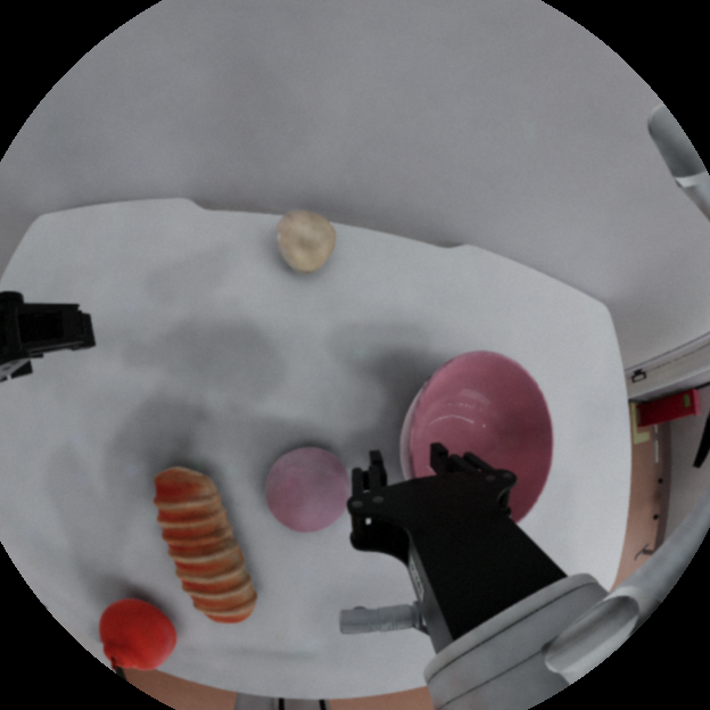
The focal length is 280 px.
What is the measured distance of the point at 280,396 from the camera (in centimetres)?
23.4

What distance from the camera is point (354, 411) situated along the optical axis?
0.800 feet

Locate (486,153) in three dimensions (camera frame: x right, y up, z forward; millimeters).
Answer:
(138, 210, 210)

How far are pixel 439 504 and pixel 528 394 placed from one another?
0.545 feet

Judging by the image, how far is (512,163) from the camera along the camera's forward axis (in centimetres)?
21.2

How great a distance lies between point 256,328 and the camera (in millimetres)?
249

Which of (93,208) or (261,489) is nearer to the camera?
(261,489)

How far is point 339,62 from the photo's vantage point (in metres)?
0.14

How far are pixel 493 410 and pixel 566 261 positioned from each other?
300mm

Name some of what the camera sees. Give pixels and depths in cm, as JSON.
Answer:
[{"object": "beige lumpy ball", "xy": [295, 238], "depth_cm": 23.1}, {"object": "orange striped bread", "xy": [191, 546], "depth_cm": 14.4}]

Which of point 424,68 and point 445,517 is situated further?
point 424,68

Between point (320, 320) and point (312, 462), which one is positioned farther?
point (320, 320)

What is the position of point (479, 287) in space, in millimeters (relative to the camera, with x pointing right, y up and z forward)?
(162, 87, 325)

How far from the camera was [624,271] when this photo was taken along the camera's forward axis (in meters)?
0.31

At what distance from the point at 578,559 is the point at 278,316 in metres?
0.54

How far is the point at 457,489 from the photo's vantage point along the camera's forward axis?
0.387 feet

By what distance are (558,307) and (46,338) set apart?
1.806 ft

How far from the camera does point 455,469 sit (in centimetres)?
15.5
